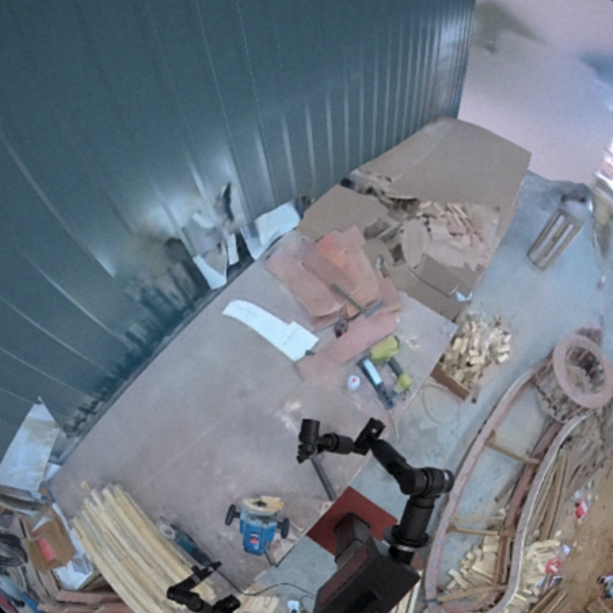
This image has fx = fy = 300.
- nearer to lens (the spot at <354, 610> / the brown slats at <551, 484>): The spot at <354, 610>
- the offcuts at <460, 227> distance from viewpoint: 182 centimeters
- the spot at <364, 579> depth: 61 centimeters
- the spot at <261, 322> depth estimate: 164 centimeters
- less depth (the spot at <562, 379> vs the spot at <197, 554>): The spot at <197, 554>
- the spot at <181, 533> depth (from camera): 105 centimeters
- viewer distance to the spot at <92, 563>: 95 centimeters
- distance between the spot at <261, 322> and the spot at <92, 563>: 183 centimeters
